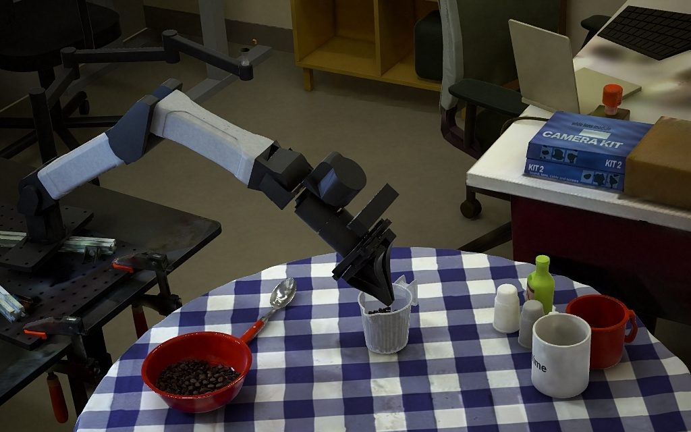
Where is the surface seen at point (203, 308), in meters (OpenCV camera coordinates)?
(-0.237, 0.155, 1.983)

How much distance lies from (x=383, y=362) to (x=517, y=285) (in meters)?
0.30

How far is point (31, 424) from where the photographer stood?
290.6 cm

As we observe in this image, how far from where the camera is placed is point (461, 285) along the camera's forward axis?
199.7 centimetres

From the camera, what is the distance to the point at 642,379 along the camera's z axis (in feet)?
5.76

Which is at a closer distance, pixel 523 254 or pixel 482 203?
pixel 523 254

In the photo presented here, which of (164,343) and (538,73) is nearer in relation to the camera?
(164,343)

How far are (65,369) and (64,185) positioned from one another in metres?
0.30

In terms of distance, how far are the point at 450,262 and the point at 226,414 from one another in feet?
1.70

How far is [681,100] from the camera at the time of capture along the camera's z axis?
2.54 metres

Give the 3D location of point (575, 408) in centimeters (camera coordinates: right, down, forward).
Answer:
(33.1, 27.7, 170.9)

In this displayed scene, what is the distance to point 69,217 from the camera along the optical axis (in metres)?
2.15

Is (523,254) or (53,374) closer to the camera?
(53,374)

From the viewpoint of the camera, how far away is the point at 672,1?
3.03 meters

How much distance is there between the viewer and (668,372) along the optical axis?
1.76 m

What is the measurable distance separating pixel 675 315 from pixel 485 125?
3.576 feet

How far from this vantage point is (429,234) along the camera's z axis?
11.683ft
